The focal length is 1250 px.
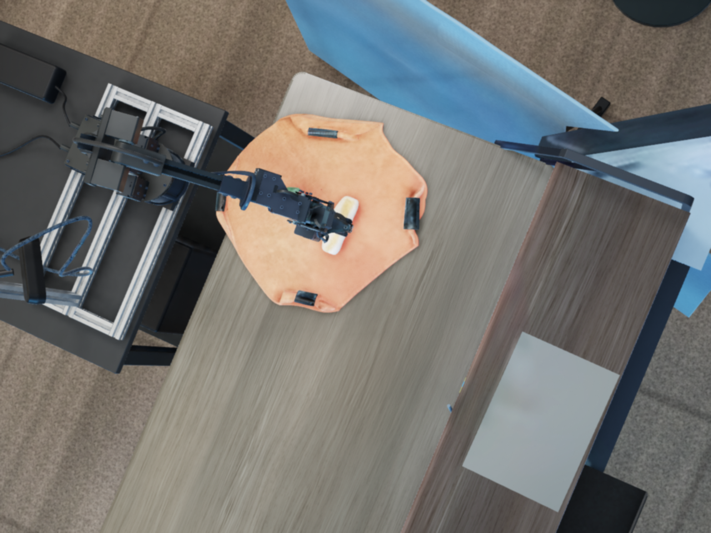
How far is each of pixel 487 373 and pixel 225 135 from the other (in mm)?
651

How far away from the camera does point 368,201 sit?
1938mm

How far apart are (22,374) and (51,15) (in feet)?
2.756

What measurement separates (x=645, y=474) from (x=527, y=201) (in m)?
0.905

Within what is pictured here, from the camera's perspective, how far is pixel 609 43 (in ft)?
8.658

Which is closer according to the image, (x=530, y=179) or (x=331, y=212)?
(x=331, y=212)

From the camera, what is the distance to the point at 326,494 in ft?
6.287

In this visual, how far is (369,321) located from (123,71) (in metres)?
0.607

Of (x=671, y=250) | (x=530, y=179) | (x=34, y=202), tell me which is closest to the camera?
(x=671, y=250)

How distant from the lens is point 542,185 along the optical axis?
1884 mm

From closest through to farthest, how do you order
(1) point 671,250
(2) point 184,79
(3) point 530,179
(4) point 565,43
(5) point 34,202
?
(1) point 671,250 → (3) point 530,179 → (5) point 34,202 → (4) point 565,43 → (2) point 184,79

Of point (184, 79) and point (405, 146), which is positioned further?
point (184, 79)

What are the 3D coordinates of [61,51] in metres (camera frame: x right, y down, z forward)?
(-0.500, -0.365, 2.129)

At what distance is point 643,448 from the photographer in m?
2.554

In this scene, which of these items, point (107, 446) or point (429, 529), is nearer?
point (429, 529)

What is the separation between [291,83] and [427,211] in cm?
30.3

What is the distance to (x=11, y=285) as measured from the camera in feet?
6.006

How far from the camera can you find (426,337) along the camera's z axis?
6.243 ft

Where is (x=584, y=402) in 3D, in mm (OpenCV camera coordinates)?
(320, 190, 1751)

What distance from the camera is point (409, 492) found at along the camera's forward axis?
74.36 inches

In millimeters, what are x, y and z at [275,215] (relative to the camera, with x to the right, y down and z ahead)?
(-126, -80, 1969)

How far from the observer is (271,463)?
6.364ft

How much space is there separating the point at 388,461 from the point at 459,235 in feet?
1.181
